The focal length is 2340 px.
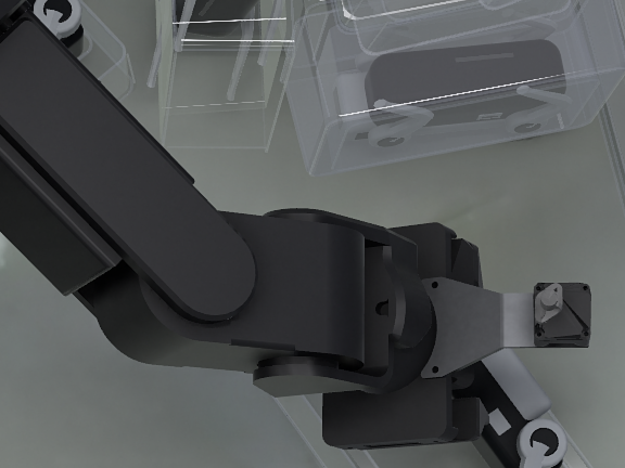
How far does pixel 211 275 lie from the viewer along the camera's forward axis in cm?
96.8

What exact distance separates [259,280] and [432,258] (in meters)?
0.128

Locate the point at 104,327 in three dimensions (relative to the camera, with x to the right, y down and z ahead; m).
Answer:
(-0.090, 0.041, 1.012)

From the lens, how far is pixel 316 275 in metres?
1.001

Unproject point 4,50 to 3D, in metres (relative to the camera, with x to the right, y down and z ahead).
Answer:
(-0.125, -0.075, 0.952)

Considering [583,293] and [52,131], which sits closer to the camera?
[52,131]

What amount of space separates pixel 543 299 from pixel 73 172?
0.220 meters

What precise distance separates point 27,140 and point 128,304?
0.085m

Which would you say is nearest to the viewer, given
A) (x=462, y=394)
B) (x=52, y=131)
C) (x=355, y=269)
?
(x=52, y=131)

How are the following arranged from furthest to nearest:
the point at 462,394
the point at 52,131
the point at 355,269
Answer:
the point at 462,394
the point at 355,269
the point at 52,131

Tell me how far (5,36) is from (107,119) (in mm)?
54

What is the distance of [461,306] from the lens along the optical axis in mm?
1074

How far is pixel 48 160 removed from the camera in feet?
3.114

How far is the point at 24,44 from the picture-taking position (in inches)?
37.65

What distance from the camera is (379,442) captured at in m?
1.084

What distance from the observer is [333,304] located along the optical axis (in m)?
1.001

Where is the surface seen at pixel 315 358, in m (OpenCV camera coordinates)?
(0.001, 0.053, 1.004)

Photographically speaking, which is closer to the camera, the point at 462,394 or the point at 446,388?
the point at 446,388

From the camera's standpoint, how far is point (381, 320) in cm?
103.9

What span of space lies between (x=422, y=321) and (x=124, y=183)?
167mm

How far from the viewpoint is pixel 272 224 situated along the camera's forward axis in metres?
0.998

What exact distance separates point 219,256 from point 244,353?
0.050m

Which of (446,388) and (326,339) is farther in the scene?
(446,388)
